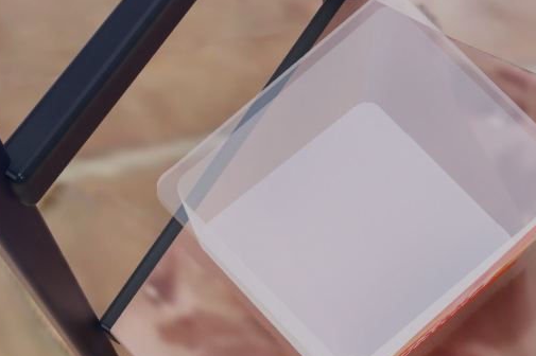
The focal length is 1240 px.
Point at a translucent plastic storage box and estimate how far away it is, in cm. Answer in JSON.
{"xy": [404, 230], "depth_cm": 84.9}
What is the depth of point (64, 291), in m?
0.72
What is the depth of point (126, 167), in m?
1.36
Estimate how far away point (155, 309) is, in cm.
82.9
